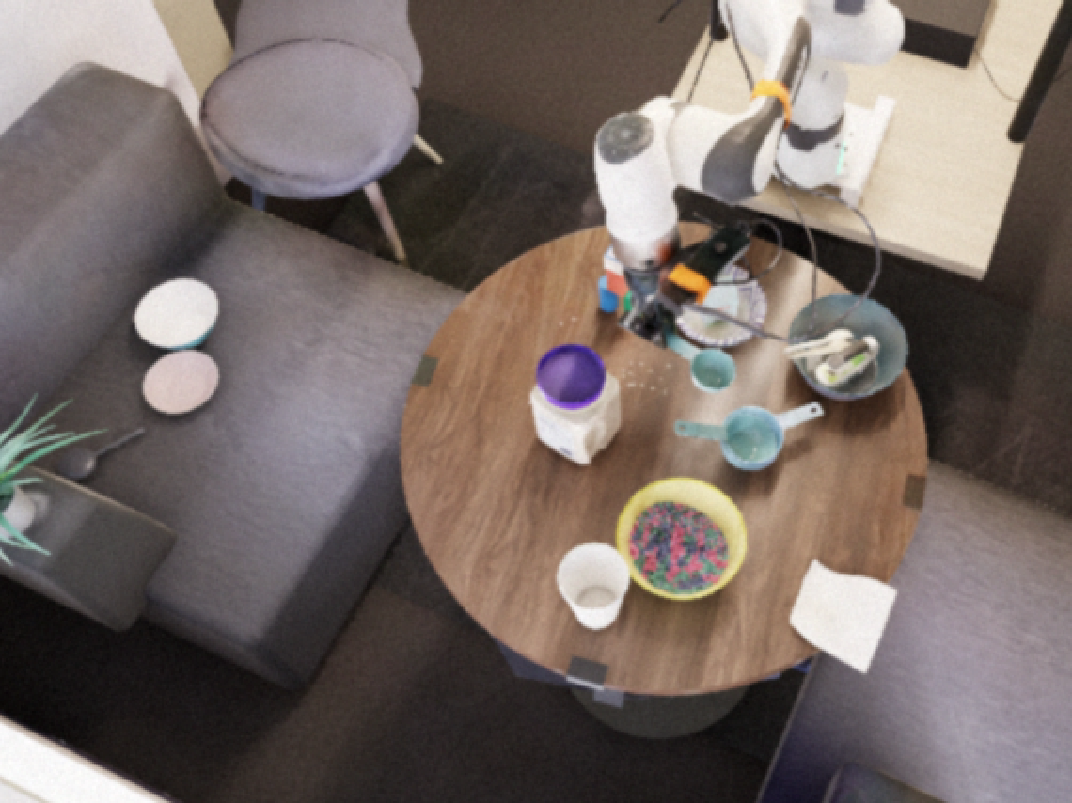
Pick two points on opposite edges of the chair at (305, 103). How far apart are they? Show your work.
Physical size ≈ 56.1 cm
Edges: (217, 77), (423, 139)
Apparent size = √((423 - 217)² + (139 - 77)²) = 215 px
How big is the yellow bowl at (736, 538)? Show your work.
Physical size ≈ 17.5 cm
Edges: (616, 538), (746, 538)
Apparent size = 746 - 616 = 130 px
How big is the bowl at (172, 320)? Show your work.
Physical size ≈ 15.3 cm
Edges: (176, 280), (176, 349)
Apparent size = 349 - 280 = 69 px
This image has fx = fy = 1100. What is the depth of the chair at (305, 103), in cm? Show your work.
Depth = focal length × physical size / apparent size = 1100 × 56.1 / 215 = 287.0 cm
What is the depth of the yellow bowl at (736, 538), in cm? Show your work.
Depth = focal length × physical size / apparent size = 1100 × 17.5 / 130 = 148.1 cm
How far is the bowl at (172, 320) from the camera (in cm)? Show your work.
Depth = focal length × physical size / apparent size = 1100 × 15.3 / 69 = 243.9 cm
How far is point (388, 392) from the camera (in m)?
2.389
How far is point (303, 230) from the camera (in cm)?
260.0
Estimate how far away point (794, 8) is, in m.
1.345
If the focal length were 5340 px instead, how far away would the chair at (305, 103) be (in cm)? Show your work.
Depth = focal length × physical size / apparent size = 5340 × 56.1 / 215 = 1393.4 cm
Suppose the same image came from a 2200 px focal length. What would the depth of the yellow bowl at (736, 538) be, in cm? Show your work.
Depth = focal length × physical size / apparent size = 2200 × 17.5 / 130 = 296.2 cm
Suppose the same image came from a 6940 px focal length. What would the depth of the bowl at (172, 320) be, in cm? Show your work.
Depth = focal length × physical size / apparent size = 6940 × 15.3 / 69 = 1538.9 cm
